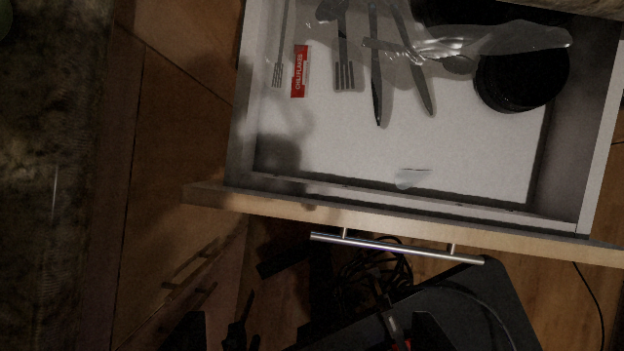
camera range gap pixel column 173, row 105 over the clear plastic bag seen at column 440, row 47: 0.07 metres
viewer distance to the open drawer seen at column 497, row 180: 0.30 metres
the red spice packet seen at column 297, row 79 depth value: 0.29 metres
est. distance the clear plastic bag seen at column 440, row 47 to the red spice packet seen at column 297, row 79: 0.17 metres
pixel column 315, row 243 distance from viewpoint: 0.89 metres
